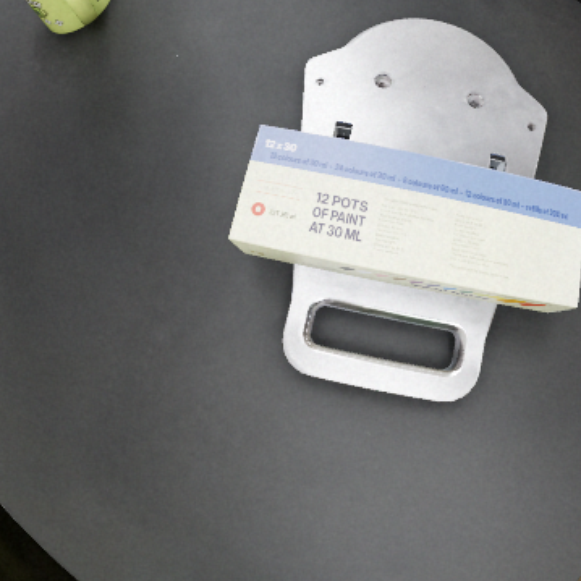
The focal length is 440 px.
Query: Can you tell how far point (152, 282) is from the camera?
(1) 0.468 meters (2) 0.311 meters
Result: 2
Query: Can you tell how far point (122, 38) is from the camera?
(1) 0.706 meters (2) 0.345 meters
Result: 2
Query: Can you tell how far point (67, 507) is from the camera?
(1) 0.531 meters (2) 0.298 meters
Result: 2
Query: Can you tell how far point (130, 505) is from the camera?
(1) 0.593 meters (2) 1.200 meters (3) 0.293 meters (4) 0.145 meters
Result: 3
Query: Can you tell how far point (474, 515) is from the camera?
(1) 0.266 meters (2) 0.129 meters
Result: 1
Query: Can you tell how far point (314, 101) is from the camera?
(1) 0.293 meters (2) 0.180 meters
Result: 1
